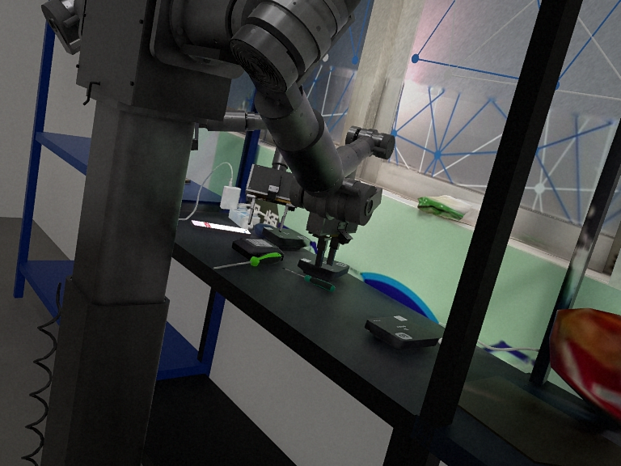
Find the distance between the screwdriver at x=267, y=260 and the camera. Use m.
=> 1.498
Find the distance between the smartphone at x=236, y=230 and the camera. Use m.
=> 1.746
Find the distance between the point at x=348, y=13 and the camera. Use m.
=> 0.758
Find the distance between the point at x=154, y=148 and the camera. Use m.
=> 1.032
Find the distance between the point at x=603, y=322 and the camera. Use m.
=> 1.051
